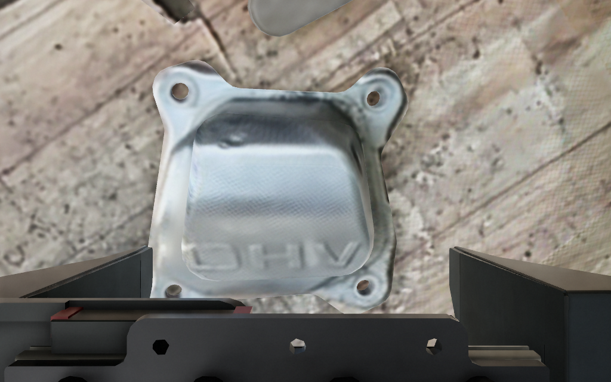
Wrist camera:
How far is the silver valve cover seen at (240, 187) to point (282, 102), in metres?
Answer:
Somewhere around 0.040 m.
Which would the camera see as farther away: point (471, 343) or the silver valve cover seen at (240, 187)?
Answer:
The silver valve cover seen at (240, 187), it's more distant.
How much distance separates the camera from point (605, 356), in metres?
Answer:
Estimated at 0.114 m.
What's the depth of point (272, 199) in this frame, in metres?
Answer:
Close to 0.238 m.
